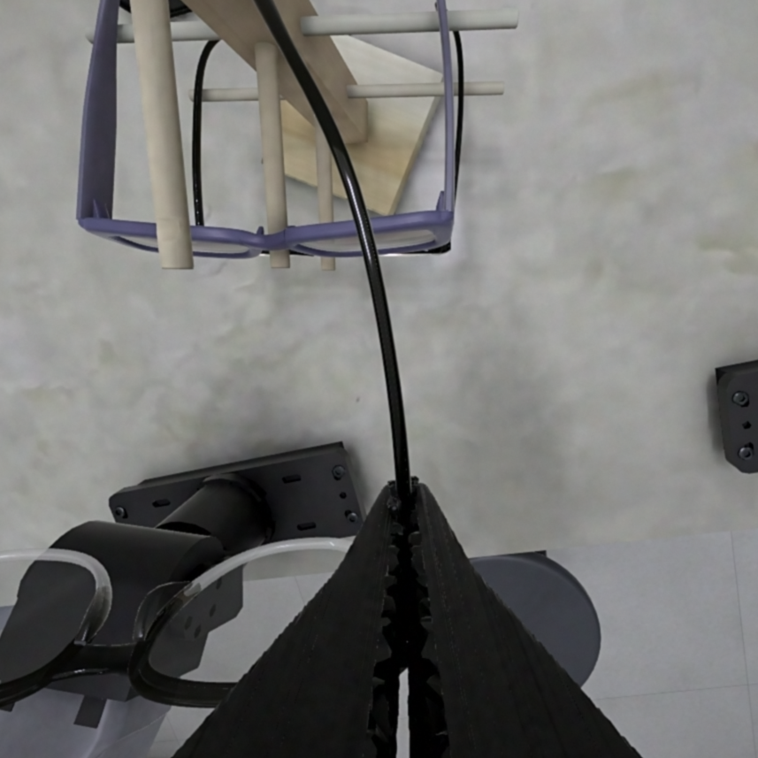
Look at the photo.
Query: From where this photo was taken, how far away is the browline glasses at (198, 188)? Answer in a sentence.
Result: The browline glasses at (198, 188) appear at a camera distance of 22.7 cm.
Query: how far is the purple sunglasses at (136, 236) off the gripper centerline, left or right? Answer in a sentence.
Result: Compared with the fingertips, the purple sunglasses at (136, 236) sit off to the side by 10.2 cm left.
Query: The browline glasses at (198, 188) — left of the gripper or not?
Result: yes
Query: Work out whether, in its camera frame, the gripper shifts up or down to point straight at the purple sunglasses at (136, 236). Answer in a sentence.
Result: Going by the hand-eye camera, the hand must shift toward the purple sunglasses at (136, 236) up.
